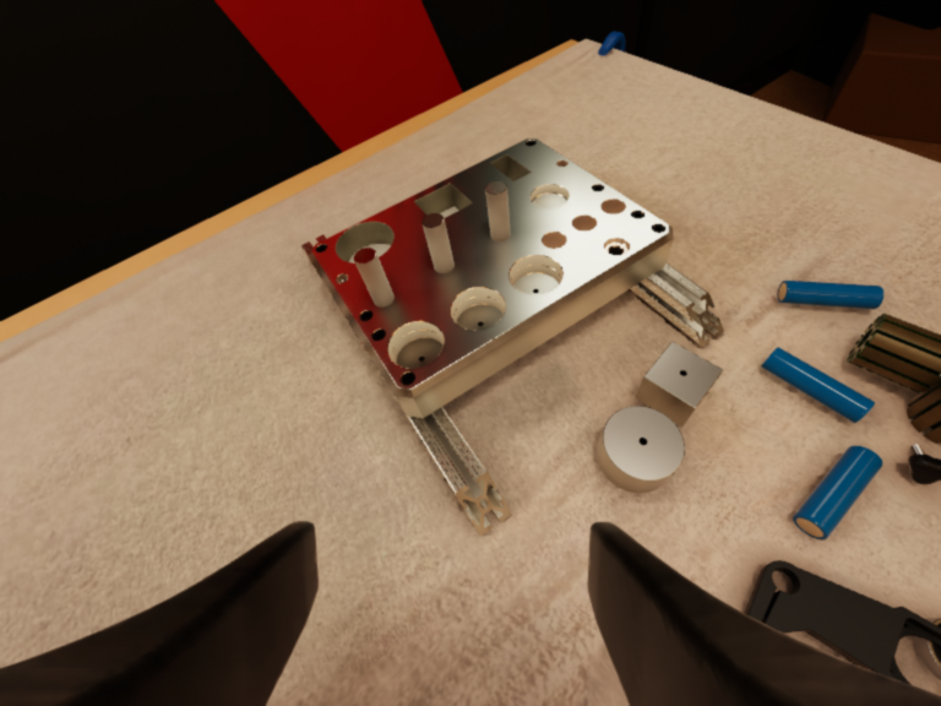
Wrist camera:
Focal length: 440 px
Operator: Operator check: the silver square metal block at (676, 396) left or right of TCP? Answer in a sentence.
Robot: From the hand's current position, the silver square metal block at (676, 396) is to the right.
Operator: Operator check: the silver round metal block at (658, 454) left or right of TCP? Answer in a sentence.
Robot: From the hand's current position, the silver round metal block at (658, 454) is to the right.
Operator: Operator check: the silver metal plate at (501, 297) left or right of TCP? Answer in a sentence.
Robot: From the hand's current position, the silver metal plate is to the right.
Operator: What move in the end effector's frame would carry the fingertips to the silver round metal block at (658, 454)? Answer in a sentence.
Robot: It's 12.3 cm right, 3.7 cm down and 15.5 cm forward in the gripper's frame.
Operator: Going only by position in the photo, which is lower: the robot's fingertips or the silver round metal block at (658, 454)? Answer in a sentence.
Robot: The robot's fingertips are lower in the photo.
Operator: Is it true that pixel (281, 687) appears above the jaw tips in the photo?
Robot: No.
